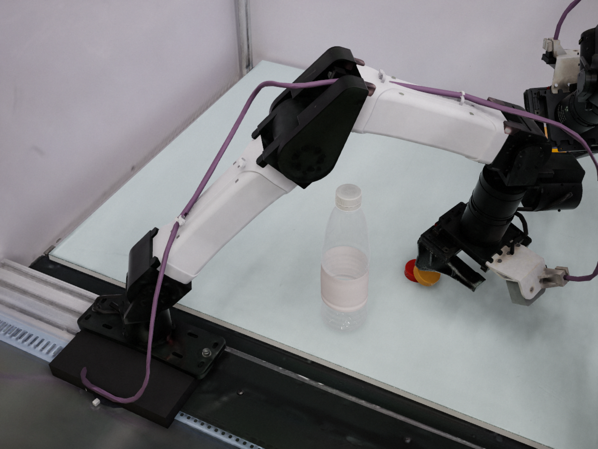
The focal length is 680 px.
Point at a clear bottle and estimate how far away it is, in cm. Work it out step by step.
Position in the image: (340, 228)
Opposite edges: (320, 265), (369, 268)
Span in pixels = sqrt((369 - 320)^2 + (268 - 265)^2) = 49 px
True span: about 6.3 cm
Depth = focal length * true span / span in pixels = 680 * 6.3 / 49 = 87.4 cm
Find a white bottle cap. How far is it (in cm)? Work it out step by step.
Position in the image: (351, 197)
Opposite edges: (347, 211), (349, 183)
Span in pixels = sqrt((349 - 347)^2 + (211 - 183)^2) = 28 px
True span: about 3.5 cm
Depth = focal length * true span / span in pixels = 680 * 3.5 / 28 = 85.0 cm
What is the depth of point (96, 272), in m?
1.044
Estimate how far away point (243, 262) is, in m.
1.058
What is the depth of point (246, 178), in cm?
74.4
